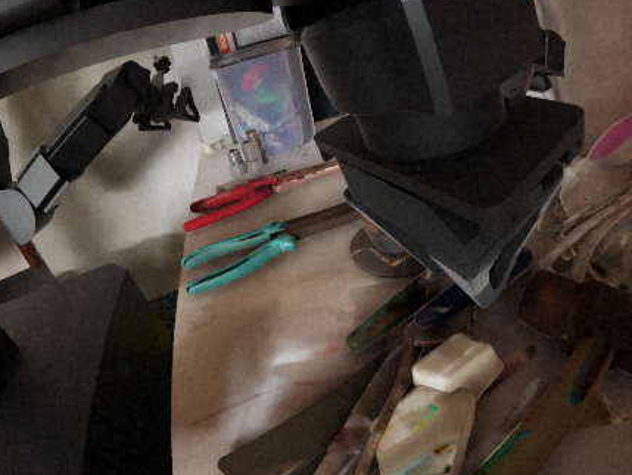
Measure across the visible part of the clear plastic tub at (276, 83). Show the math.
Physical size ≈ 14.2 cm
Edge pixels: (228, 113), (307, 90)
Size in pixels = √((307 - 228)² + (113 - 90)²) = 82 px
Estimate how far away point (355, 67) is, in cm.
8.5
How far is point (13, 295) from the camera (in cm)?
108.5
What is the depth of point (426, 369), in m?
0.128
